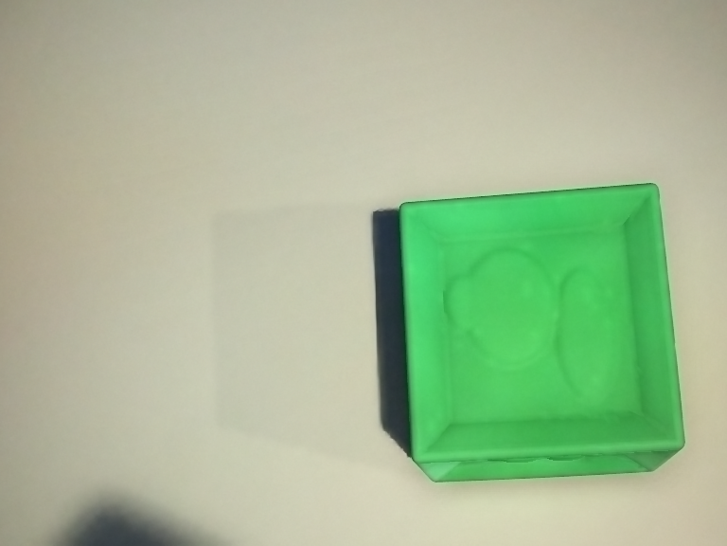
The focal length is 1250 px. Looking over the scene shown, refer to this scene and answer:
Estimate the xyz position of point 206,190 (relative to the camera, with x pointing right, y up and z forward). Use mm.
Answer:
(-41, 21, 325)

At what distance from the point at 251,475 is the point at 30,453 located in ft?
0.19

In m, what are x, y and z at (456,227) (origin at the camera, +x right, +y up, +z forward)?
(0.019, 0.009, 0.261)

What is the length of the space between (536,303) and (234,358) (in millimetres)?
91

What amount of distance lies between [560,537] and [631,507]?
0.02m

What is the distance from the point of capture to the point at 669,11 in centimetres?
32.0

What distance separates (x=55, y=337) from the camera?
1.054 feet

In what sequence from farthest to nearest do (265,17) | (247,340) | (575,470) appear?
(265,17), (247,340), (575,470)

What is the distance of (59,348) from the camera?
12.62 inches

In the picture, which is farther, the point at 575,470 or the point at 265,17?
the point at 265,17

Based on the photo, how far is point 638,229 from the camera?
25.5cm

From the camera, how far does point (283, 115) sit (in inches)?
12.88

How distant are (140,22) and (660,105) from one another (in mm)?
139

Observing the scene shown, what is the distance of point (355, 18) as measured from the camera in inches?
13.03

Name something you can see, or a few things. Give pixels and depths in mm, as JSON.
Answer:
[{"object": "green cube", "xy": [507, 393], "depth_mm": 252}]

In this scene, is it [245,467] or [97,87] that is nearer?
[245,467]

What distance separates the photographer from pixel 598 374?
0.25 meters

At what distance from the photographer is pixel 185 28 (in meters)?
0.34
